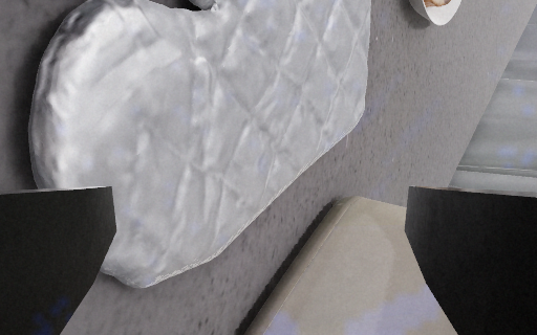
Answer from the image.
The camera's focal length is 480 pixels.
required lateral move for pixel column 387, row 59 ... right
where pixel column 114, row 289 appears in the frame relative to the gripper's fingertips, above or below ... below
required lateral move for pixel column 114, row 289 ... left
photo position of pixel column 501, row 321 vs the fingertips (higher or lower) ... lower
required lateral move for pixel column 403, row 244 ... right
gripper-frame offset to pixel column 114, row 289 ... left 6.7 centimetres, down 8.3 centimetres, forward 9.3 centimetres
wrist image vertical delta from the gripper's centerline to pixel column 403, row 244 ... down 11.4 centimetres
